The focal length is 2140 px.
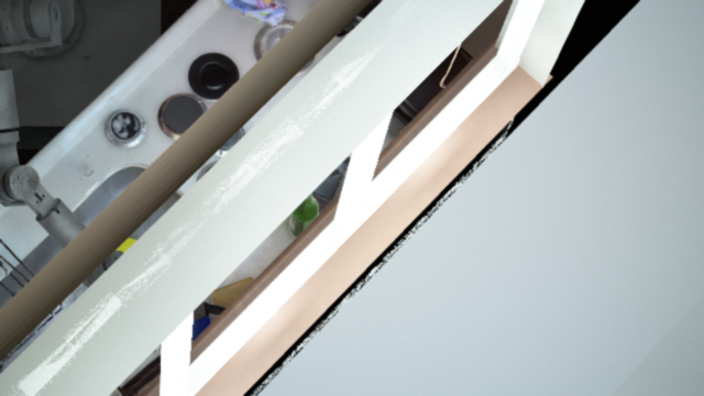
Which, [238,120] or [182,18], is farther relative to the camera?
[182,18]

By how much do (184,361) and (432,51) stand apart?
0.833 m

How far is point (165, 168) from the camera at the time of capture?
3.002 m

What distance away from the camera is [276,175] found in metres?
3.094

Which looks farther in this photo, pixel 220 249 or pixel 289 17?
pixel 289 17

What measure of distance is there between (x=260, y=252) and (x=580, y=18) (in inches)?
60.44

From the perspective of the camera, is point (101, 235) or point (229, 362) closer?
point (101, 235)

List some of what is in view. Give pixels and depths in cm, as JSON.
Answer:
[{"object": "black white mottled disc", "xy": [123, 127], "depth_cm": 455.4}]

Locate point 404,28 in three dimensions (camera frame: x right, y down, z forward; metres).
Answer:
(0.078, -0.254, 3.186)

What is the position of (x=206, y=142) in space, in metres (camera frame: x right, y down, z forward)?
(-0.206, -0.079, 3.023)

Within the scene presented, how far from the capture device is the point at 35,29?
4.089 m

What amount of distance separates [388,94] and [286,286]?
100.5 centimetres

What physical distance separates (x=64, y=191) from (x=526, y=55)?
3.376ft

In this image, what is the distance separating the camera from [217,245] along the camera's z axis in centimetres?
305.2

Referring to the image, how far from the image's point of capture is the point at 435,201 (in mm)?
5378

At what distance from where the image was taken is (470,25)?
3197 millimetres

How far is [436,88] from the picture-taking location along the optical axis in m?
4.434

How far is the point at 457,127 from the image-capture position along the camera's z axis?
4.255 meters
